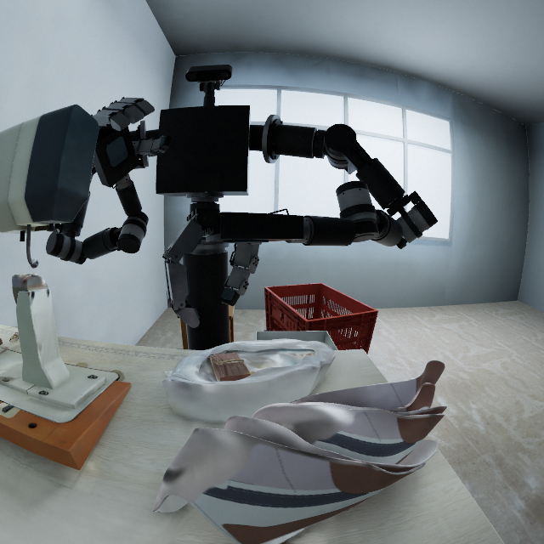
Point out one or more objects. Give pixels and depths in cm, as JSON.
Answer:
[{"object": "stacked shoe uppers", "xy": [393, 399], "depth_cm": 21.3}, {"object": "red crate", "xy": [292, 320], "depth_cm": 135.2}, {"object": "white sewing machine", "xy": [57, 147], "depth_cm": 25.7}]

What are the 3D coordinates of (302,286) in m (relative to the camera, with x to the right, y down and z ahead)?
(0.200, 0.099, 1.806)

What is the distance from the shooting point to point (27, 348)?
0.949 ft

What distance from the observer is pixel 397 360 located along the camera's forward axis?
6.297ft

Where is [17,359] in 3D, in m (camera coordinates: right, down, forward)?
(-0.519, 0.179, 0.366)

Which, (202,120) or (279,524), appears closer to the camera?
(279,524)

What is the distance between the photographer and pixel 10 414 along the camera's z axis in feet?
0.691

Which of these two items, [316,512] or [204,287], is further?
[204,287]

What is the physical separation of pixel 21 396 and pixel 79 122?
0.414 meters

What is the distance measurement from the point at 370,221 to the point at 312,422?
0.387m

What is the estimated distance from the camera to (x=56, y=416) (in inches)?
9.72

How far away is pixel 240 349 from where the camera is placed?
48.9 centimetres

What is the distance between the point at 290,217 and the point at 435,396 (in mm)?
1720

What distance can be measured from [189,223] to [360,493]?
32.8cm

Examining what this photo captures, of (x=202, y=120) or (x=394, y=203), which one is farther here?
(x=202, y=120)

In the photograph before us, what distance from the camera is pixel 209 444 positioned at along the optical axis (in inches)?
6.46

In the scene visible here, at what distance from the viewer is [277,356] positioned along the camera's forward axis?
49.5 cm

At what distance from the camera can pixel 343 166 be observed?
0.813 metres
